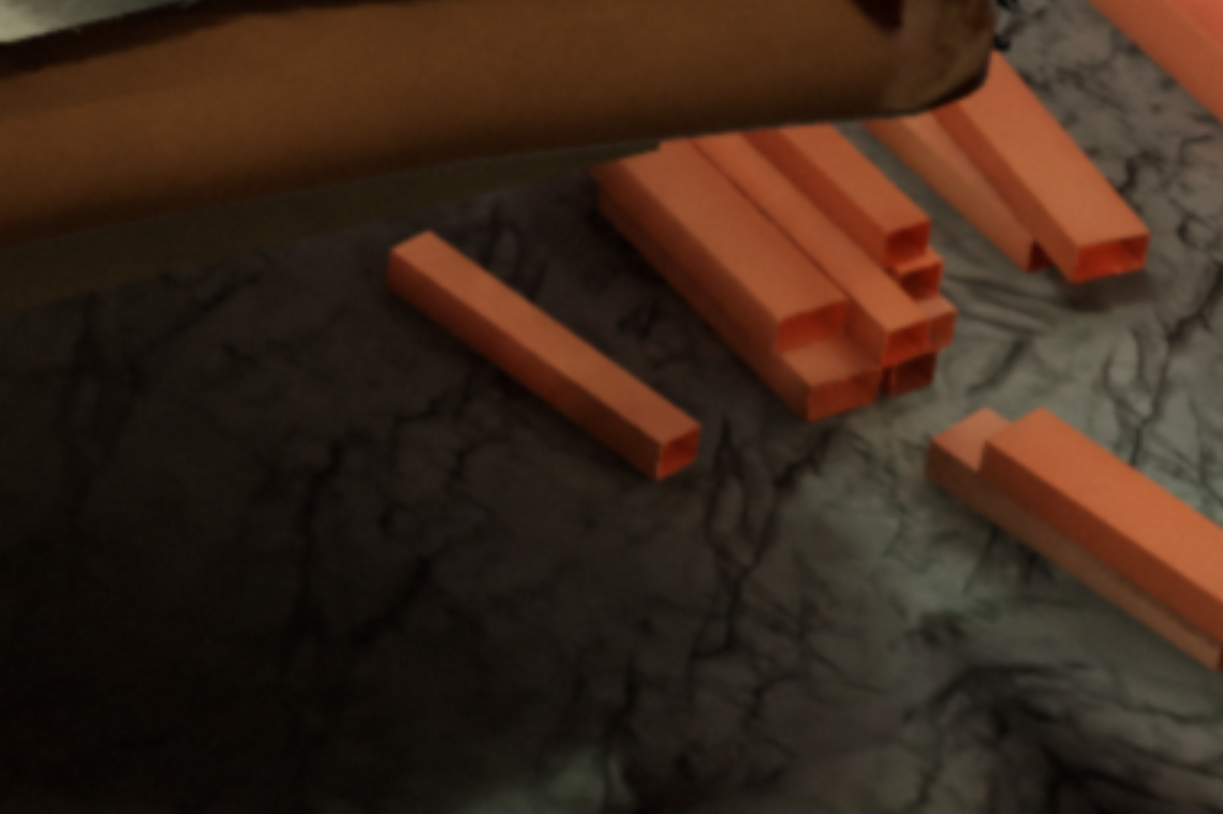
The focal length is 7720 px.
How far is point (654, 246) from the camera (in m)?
3.213
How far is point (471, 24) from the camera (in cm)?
266.8
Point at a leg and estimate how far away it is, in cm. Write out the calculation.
Position in the image: (645, 435)
Edges: (394, 247), (691, 462)
Size in pixels = √((691 - 394)² + (462 - 247)²) = 367 px
Real size ≈ 15.8 cm
Depth = focal length × real size / size in pixels = 7720 × 15.8 / 367 = 332.4 cm
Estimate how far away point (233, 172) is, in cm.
262.5
